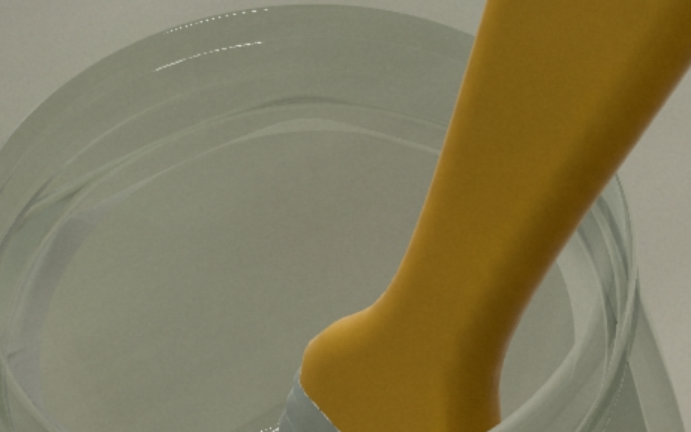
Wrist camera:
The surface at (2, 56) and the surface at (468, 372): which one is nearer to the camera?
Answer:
The surface at (468, 372)
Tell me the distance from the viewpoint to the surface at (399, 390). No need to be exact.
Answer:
8 cm
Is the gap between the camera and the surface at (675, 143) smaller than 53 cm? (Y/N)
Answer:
Y
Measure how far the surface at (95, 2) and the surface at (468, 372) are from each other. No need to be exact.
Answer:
21 cm
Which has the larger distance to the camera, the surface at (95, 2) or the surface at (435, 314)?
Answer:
The surface at (95, 2)
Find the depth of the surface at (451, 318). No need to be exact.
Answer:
7 cm
